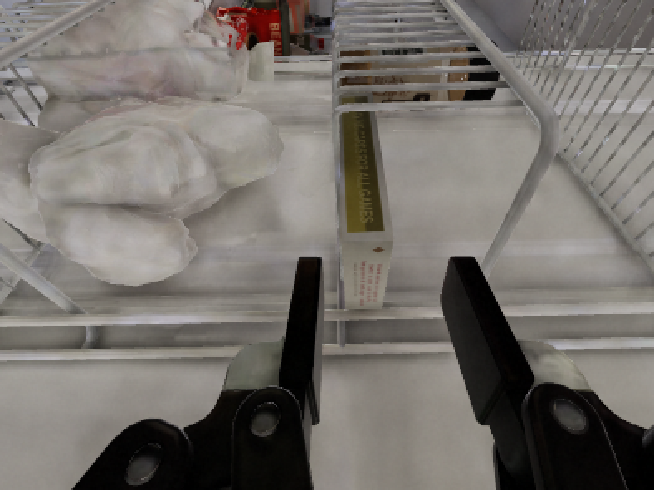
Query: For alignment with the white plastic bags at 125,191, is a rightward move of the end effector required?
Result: no
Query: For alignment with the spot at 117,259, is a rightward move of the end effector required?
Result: no
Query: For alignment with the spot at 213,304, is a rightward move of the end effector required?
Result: no
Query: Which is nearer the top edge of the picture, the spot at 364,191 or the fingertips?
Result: the spot at 364,191
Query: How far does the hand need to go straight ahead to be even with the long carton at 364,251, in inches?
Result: 0.4
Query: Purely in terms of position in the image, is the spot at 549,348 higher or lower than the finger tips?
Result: lower
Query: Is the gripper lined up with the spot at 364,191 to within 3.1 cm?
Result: yes
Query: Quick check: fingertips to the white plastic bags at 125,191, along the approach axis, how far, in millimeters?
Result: 68
